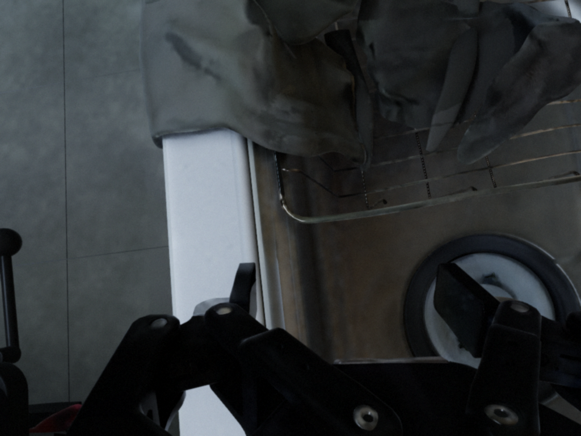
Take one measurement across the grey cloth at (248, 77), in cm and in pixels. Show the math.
Real size ~ 18.1 cm
Edge pixels: (140, 69), (354, 86)
Size in the image = sqrt((354 - 140)**2 + (86 - 69)**2) = 215 px
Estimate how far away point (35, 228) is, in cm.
118.3
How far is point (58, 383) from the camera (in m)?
1.099
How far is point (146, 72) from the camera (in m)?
0.256
